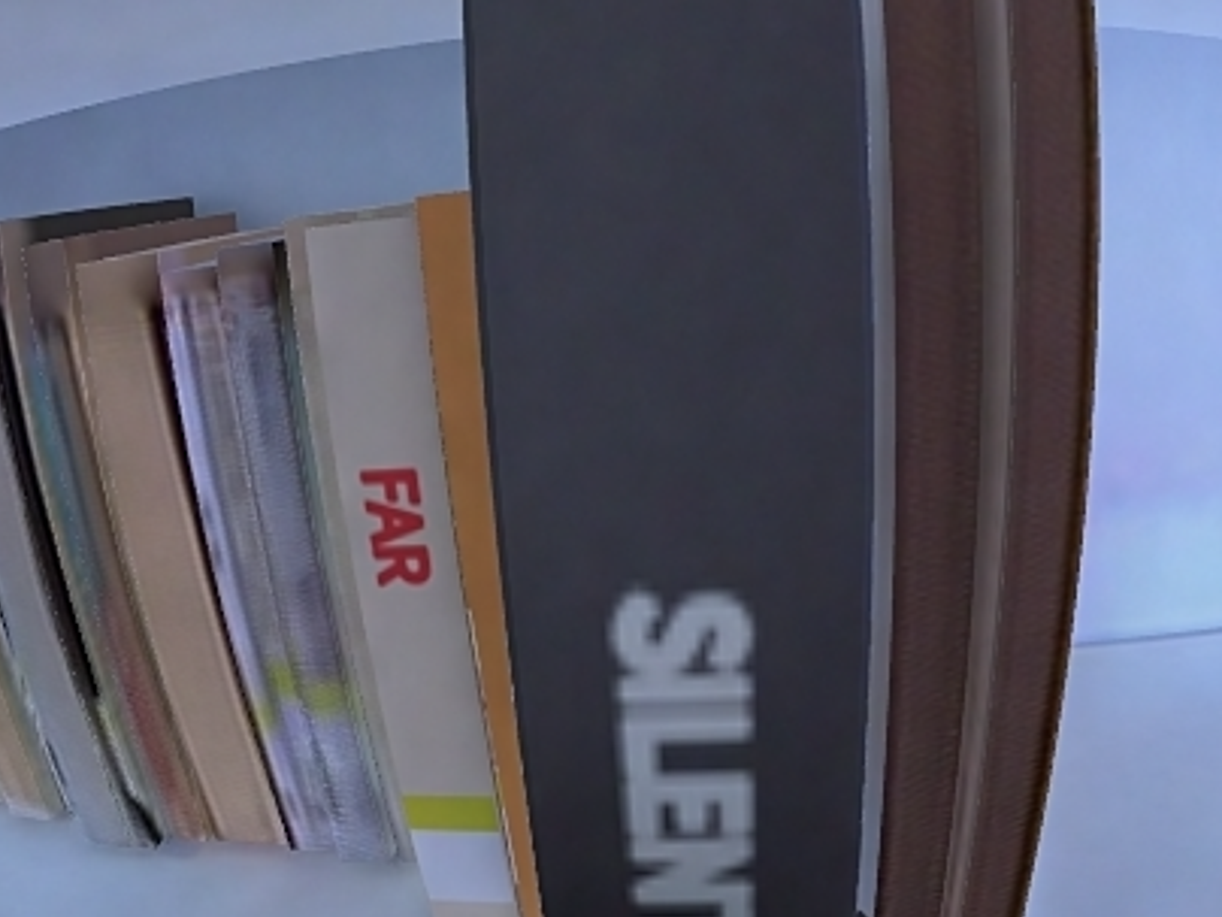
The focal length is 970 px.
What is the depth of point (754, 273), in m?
0.062
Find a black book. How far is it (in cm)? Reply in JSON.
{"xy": [745, 125], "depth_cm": 6.0}
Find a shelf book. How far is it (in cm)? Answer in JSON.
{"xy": [294, 470], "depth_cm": 25.9}
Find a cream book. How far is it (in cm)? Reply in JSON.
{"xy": [428, 715], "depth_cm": 23.4}
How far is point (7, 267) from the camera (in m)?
0.241
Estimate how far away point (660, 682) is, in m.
0.070
